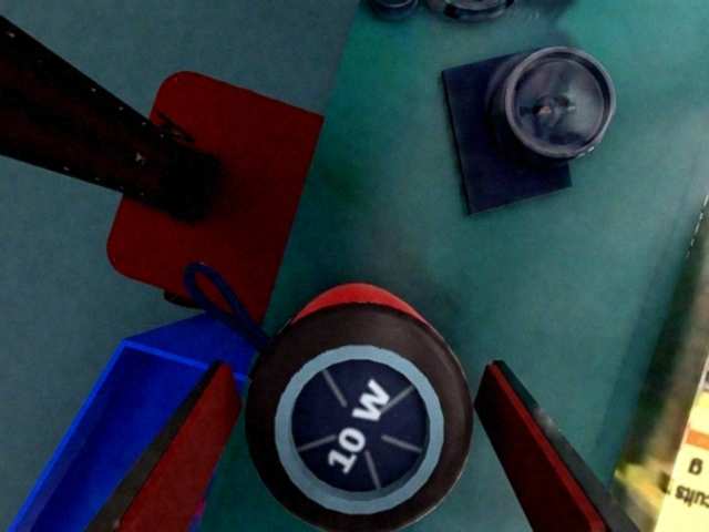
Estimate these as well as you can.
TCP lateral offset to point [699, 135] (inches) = right 9.2
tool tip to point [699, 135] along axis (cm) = 11.9
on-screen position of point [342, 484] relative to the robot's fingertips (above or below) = below
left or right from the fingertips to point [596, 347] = right
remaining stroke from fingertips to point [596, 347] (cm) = 5.9
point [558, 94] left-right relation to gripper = right
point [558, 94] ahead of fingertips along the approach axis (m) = 0.115
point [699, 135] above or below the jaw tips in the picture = above
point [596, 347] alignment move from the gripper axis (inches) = right 6.4, then down 1.5
